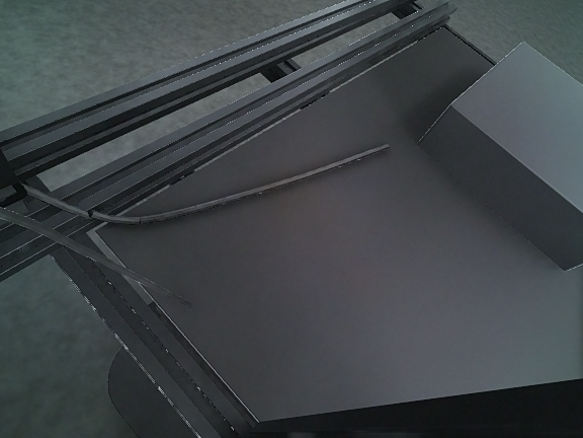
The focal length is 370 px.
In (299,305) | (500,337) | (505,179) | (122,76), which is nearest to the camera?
(299,305)

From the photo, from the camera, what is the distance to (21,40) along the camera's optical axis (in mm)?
1294

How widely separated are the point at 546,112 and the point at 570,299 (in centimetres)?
23.1

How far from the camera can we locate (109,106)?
34.2cm

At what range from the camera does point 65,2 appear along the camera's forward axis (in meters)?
1.448

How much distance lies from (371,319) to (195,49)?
4.986 feet

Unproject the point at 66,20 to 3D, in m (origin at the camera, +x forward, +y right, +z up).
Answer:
(1.401, -0.874, 0.767)

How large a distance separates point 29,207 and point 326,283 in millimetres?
248

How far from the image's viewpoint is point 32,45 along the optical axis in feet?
4.255

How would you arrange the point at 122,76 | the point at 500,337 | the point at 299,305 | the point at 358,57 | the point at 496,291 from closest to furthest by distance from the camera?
the point at 299,305
the point at 500,337
the point at 496,291
the point at 358,57
the point at 122,76

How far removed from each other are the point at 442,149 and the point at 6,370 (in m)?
1.008

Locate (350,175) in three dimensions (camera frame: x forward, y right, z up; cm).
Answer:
(41.3, 6.6, 4.8)

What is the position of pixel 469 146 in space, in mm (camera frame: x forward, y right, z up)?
(427, 206, 84)

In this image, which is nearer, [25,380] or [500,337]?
[500,337]

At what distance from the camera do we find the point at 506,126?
16.74 inches

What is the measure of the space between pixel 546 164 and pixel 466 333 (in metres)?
0.211

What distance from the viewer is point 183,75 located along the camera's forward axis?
39.0cm

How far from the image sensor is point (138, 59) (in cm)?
140.8

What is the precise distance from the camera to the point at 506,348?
14.12 inches

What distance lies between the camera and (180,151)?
0.334 m

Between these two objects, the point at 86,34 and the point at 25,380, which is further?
the point at 86,34

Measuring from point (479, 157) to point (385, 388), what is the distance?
0.281m

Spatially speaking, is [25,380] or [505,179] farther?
[25,380]
